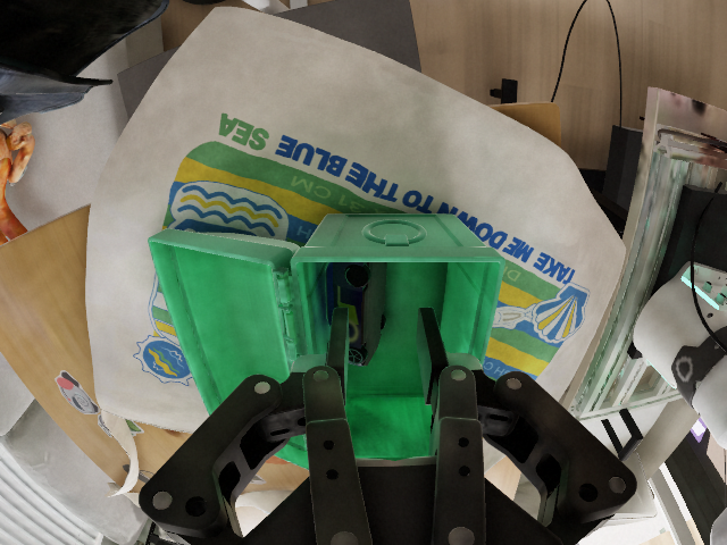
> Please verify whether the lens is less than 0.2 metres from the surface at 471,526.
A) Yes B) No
A
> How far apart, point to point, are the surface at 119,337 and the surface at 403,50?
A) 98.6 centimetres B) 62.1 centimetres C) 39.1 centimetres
B
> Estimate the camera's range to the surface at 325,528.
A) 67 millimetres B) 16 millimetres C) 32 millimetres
A
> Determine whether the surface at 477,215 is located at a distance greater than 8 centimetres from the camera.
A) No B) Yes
B
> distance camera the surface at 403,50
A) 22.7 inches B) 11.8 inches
A
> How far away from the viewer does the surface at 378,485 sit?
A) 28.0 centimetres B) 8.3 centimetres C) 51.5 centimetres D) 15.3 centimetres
B
